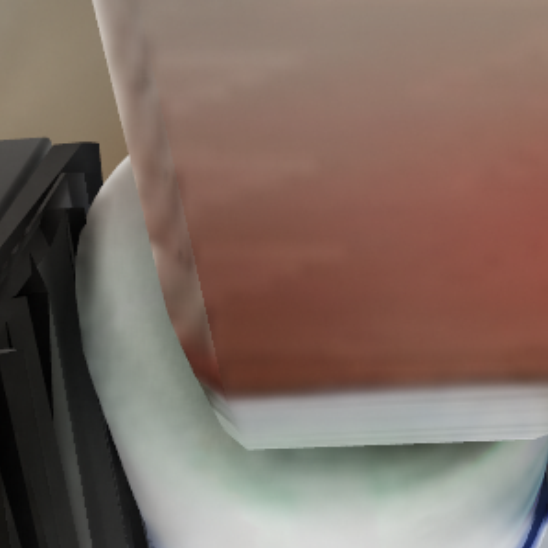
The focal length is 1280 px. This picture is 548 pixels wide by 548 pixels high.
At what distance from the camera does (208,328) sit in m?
0.041

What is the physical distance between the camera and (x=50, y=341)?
62 mm

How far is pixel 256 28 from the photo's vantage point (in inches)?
1.41

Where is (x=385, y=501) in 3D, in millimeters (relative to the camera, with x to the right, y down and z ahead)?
(5, 11, 62)

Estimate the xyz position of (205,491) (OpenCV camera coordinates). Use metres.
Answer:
(-0.003, 0.011, 0.064)

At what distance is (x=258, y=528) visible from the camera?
0.212ft

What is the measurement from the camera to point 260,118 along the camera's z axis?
0.037m

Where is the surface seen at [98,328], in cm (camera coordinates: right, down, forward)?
(-0.9, 0.3, 6.6)

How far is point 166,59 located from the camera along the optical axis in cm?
3.7

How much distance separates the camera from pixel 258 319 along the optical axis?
4.0 cm

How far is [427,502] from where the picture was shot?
0.207ft

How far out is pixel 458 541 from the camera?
0.069 metres
